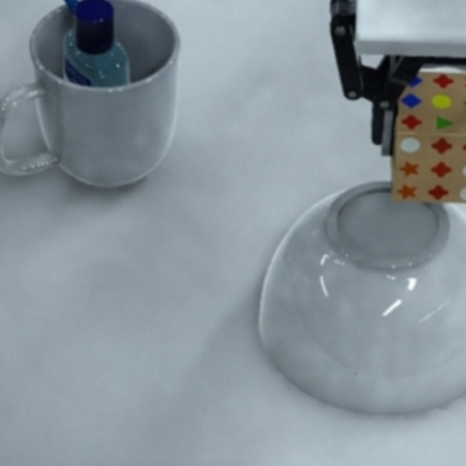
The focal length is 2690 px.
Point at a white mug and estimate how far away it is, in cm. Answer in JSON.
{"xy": [110, 141], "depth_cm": 166.2}
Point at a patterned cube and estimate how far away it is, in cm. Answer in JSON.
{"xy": [448, 142], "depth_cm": 152.1}
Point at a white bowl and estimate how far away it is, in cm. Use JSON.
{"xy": [382, 320], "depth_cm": 155.1}
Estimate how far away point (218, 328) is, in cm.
162.2
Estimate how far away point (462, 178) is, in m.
1.539
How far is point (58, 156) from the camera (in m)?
1.689
